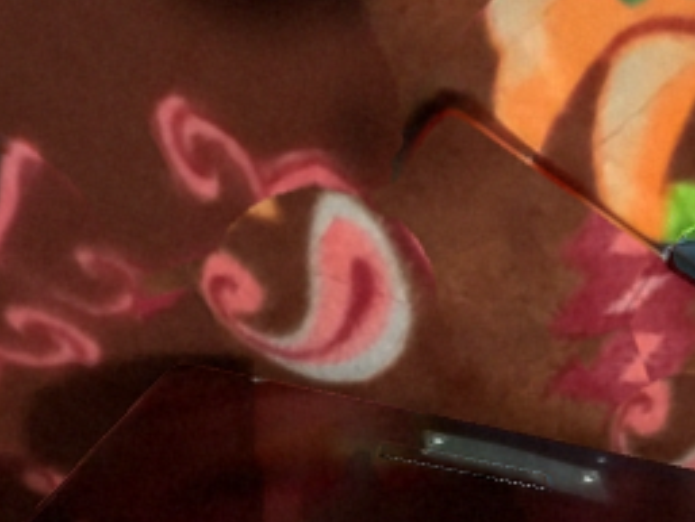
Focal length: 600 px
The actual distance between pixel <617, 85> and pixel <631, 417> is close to 12.9 centimeters.
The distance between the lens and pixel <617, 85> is 18.5 centimeters.
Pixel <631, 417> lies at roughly 22.3 centimeters from the camera.
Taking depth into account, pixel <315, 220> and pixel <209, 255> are 4.1 centimeters apart.
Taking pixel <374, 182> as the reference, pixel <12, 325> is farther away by 4.5 centimeters.
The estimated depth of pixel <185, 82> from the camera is 21.5 centimeters.
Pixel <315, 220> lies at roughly 22.2 centimeters from the camera.
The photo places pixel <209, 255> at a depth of 23.4 centimeters.
